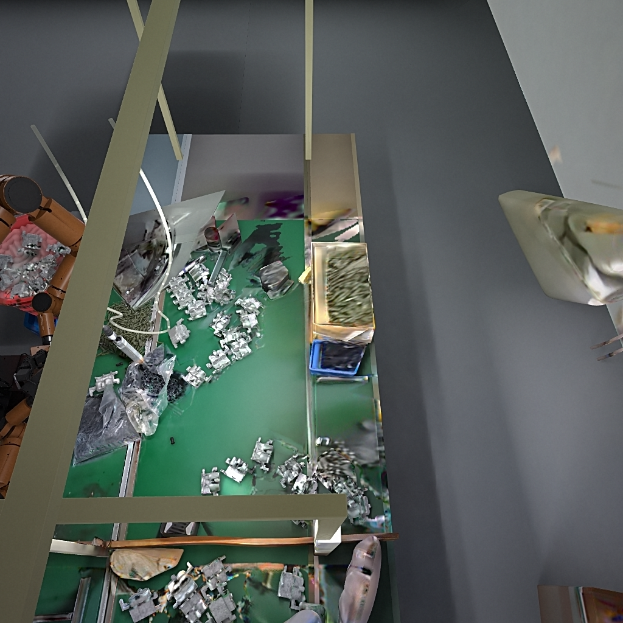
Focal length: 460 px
How far apart are the surface at column 329, row 341 and the surface at column 486, row 552 in real space, point to point? Answer in centimeters. -> 127 centimeters.
Please determine whether the surface at column 311, row 476 is closer to the camera than the surface at column 274, row 170. -> Yes.
How far off is the surface at column 311, row 476 from the surface at column 342, row 214? Answer in centimeters. -> 120 centimeters.
